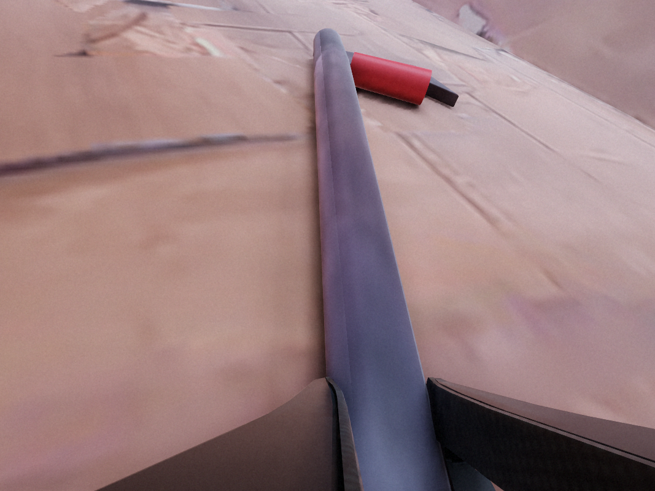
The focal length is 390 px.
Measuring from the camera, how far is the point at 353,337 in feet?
0.25

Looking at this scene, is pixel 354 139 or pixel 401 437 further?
pixel 354 139

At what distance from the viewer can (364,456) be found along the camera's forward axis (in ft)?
0.20

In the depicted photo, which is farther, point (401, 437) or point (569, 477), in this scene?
point (401, 437)

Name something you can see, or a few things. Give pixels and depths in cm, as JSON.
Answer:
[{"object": "red cylinder", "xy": [364, 78], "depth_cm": 22.3}]

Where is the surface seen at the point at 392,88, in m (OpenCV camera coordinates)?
(0.037, -0.090, 0.223)

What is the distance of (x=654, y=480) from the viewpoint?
0.03 meters

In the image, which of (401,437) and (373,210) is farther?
(373,210)

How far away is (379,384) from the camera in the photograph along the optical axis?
69mm

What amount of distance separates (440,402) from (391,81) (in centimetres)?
19.6

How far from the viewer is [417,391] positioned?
0.07 metres

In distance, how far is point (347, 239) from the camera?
9.7 cm

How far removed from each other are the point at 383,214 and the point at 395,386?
54 mm

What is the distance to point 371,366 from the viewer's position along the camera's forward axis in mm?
71

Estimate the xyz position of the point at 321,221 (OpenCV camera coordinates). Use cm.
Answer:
(-0.2, -0.7, 11.2)

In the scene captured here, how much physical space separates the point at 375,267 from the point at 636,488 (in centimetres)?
6.3

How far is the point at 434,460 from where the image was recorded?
2.45 inches
